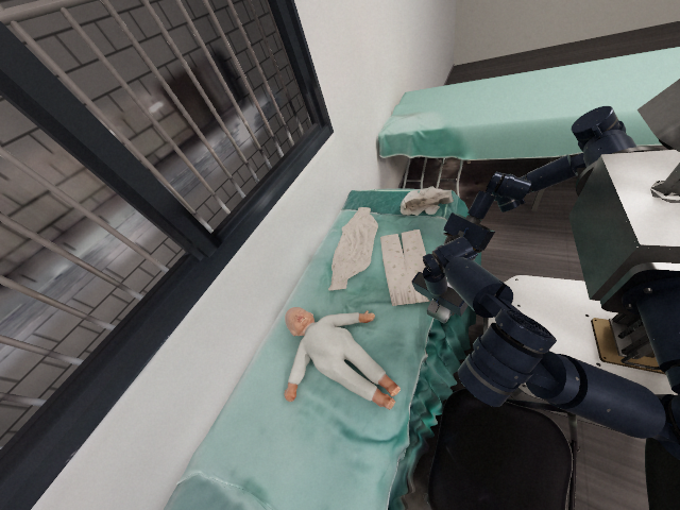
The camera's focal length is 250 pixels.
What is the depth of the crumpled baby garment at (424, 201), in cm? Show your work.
True span ≈ 28.5 cm
Endpoints: (399, 207), (452, 195)
Span in pixels = √((452 - 399)² + (207 - 195)²) = 54 px
Depth = focal length · true span / span in pixels = 250 · 28.5 / 54 = 131.9 cm
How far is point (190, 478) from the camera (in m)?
0.81
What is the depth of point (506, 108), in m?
1.51
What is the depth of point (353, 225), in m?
1.33
